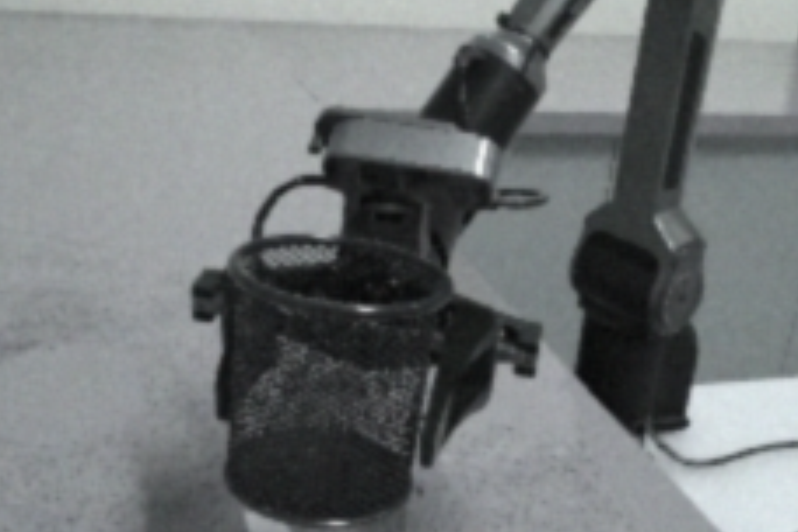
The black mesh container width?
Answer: about 7.8 cm
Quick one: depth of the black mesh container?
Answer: about 41.7 cm
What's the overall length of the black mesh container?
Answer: about 12.8 cm
